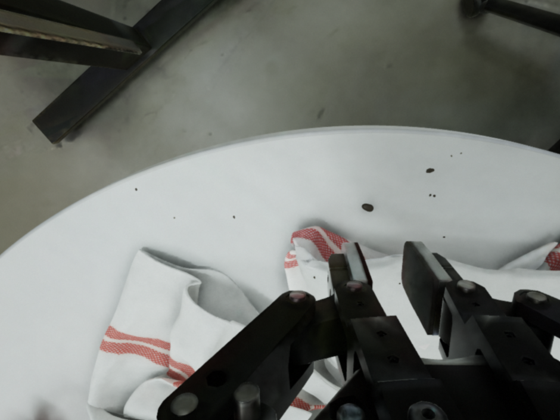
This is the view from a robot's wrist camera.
Input: From this vantage point, how far off is the surface at x=288, y=236?
Output: Around 11 inches
Input: I'd like the distance from the camera to the surface at x=393, y=73.
Output: Around 37 inches
Input: I want to know how far the surface at x=145, y=326 is from the camera.
Output: Around 11 inches
Input: how far the surface at x=145, y=326 from the surface at x=393, y=73
Output: Around 34 inches
Input: The surface at x=244, y=339 is it farther from camera than the surface at x=377, y=226? True or false?
Output: False
Input: Tell me the distance from the camera to the surface at x=152, y=384.
Output: Around 12 inches
Input: I'd like the distance from the camera to the surface at x=362, y=211.
Output: Around 11 inches
